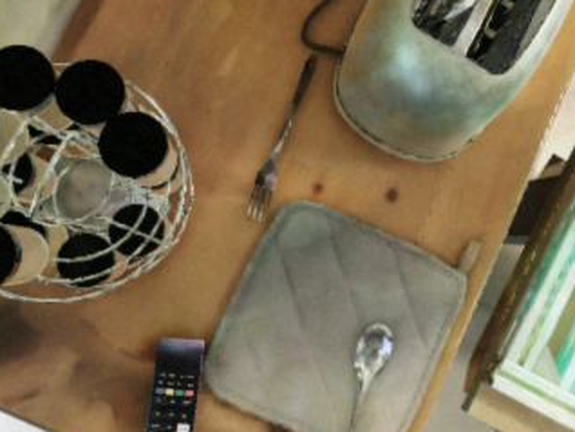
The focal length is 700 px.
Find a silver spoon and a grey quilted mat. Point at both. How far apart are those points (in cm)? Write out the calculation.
Silver spoon: at (378, 338), depth ~ 69.6 cm
Grey quilted mat: at (375, 273), depth ~ 70.9 cm
Offset across the image ~ 6.2 cm
Depth offset = 70.9 - 69.6 = 1.3 cm
Distance = sqrt(offset across the image**2 + depth offset**2) = sqrt(6.2**2 + 1.3**2) = 6.3 cm
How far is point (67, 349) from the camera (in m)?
0.668
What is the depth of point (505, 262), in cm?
166.1
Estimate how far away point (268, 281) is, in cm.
69.1
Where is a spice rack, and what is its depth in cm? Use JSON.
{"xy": [89, 179], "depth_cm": 68.1}
